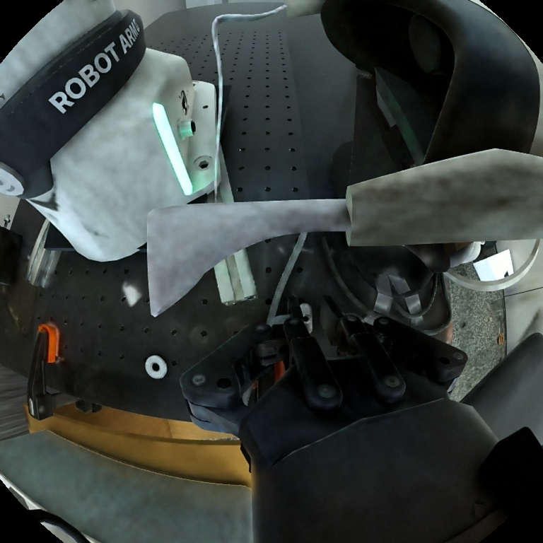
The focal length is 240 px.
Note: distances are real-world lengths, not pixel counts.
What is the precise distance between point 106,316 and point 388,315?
257 millimetres

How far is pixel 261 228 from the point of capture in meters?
0.055

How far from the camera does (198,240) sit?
53 millimetres

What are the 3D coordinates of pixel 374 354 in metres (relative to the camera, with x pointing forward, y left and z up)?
(0.088, -0.043, -0.035)

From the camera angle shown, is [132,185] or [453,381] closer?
[453,381]

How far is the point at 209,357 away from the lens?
9.4cm

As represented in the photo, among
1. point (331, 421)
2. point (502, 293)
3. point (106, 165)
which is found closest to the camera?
point (331, 421)

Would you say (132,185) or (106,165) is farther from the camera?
(132,185)

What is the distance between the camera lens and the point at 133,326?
17.2cm

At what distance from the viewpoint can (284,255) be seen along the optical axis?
0.629 ft

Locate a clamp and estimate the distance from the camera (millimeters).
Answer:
(37, 399), 120 millimeters

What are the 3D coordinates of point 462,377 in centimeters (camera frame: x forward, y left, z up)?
(89.7, -104.3, -58.3)

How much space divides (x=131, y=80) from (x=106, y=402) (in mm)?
257

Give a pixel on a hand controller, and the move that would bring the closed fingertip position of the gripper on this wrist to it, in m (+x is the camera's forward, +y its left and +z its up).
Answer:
(486, 285), offset (-0.072, -0.103, 0.018)

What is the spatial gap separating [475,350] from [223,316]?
148.2cm

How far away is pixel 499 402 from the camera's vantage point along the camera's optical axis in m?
0.182

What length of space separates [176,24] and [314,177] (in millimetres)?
686

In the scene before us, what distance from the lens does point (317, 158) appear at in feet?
0.764

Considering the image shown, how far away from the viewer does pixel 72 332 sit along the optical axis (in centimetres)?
16.6

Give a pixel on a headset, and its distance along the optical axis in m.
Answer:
(474, 146), 0.035 m
